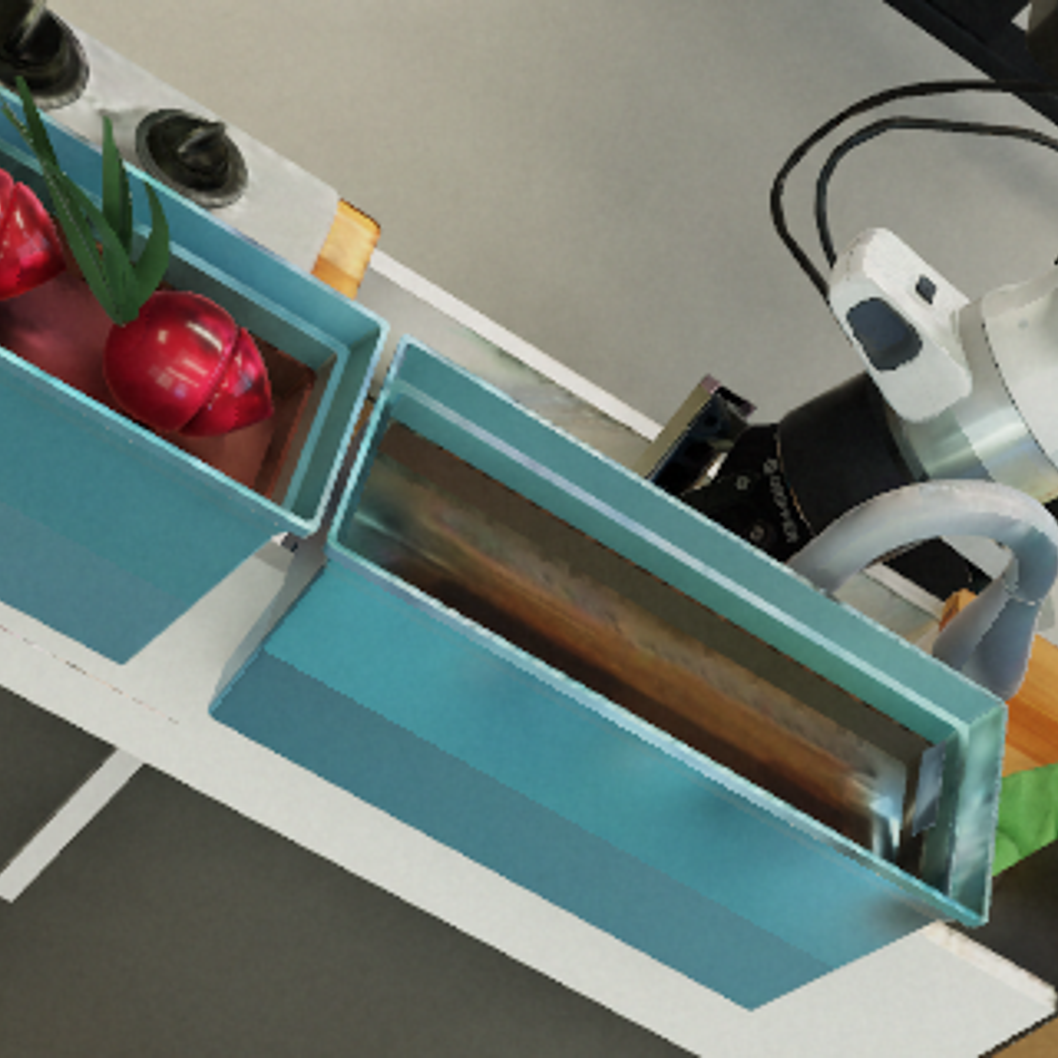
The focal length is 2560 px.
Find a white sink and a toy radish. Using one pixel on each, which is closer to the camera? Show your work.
White sink: pixel (84, 791), depth ≈ 96.9 cm
Toy radish: pixel (209, 381), depth ≈ 79.7 cm
Comparison: 79.7 < 96.9
Answer: toy radish
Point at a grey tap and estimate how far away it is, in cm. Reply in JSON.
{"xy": [996, 613], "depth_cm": 96.0}
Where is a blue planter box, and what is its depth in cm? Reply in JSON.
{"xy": [715, 917], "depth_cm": 90.0}
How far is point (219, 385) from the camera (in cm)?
79.9
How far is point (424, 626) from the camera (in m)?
0.81
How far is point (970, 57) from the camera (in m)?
2.42
